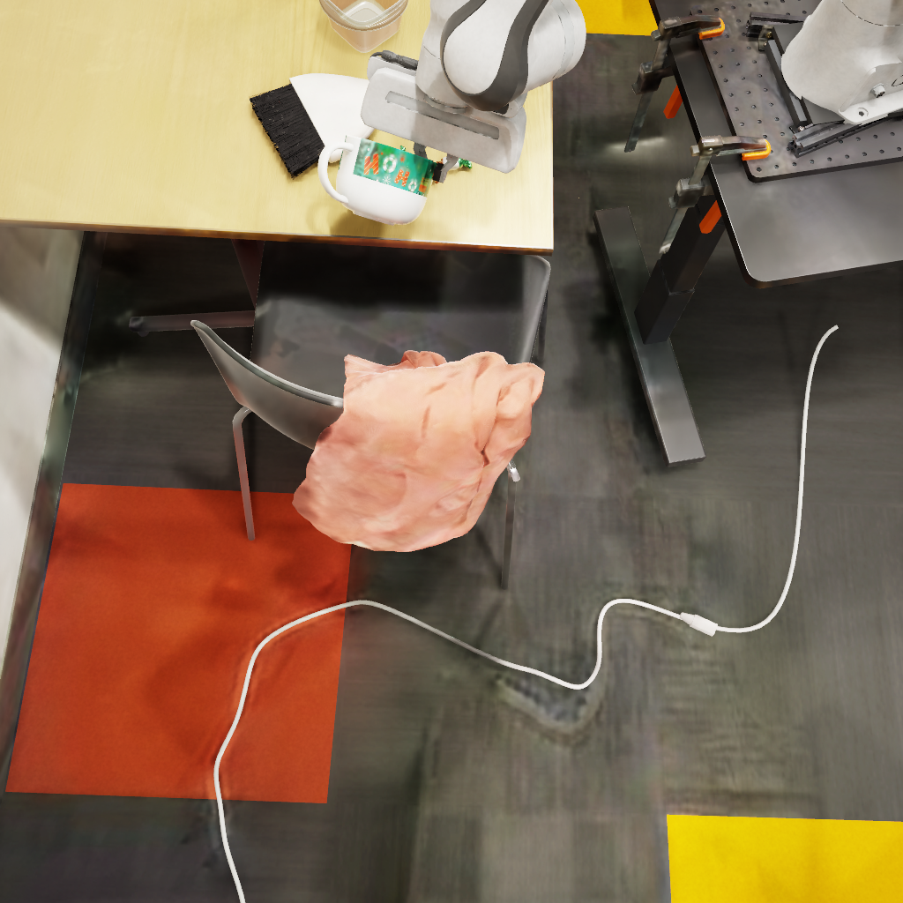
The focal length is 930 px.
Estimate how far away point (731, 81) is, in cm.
130.8
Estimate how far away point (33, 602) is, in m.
1.79
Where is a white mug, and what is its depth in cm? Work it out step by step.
Pixel: (399, 173)
Endpoints: (318, 163), (426, 197)
Size in pixels = √((426 - 318)² + (197 - 163)²) = 113 px
Actual size ≈ 14.1 cm
Depth = focal length × actual size / size in pixels = 930 × 14.1 / 113 = 116.0 cm
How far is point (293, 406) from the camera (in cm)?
125.4
